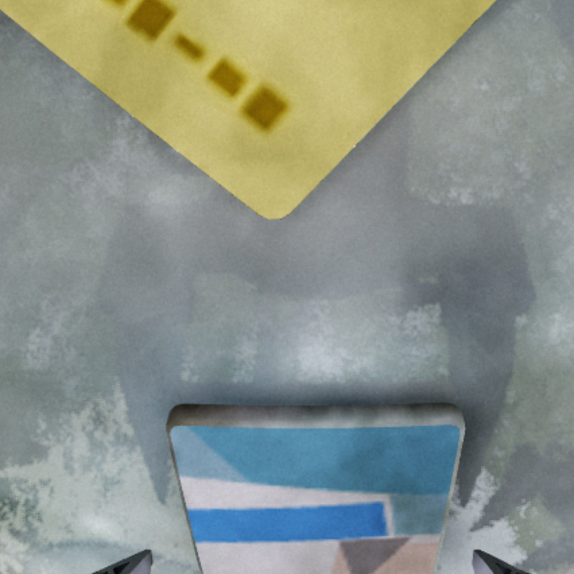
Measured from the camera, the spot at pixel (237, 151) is 4 in away.
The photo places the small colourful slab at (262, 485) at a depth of 6 in.
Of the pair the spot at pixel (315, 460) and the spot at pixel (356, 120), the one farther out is the spot at pixel (315, 460).
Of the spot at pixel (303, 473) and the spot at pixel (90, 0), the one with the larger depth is the spot at pixel (303, 473).
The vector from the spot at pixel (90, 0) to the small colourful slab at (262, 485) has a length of 4 in.
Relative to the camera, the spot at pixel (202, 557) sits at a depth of 6 in.
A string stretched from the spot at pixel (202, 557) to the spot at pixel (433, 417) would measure 3 in.
